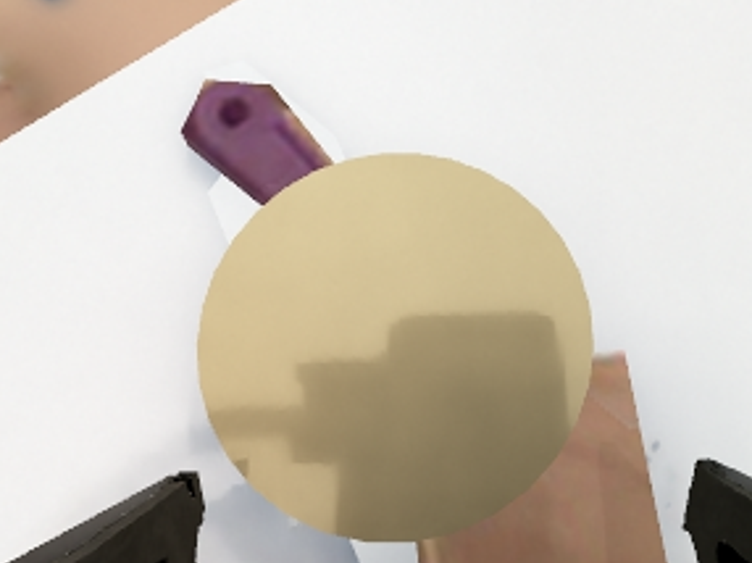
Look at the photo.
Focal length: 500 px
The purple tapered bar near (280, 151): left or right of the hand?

left

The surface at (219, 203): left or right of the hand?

left

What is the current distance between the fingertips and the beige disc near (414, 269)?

0.058 m

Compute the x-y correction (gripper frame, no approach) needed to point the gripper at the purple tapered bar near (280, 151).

0.051 m to the left / 0.049 m up

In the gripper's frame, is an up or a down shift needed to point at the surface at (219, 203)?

up

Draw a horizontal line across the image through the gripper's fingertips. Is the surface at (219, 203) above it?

yes

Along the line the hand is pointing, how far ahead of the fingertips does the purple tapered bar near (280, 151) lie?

0.099 m

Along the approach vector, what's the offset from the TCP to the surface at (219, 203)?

0.094 m

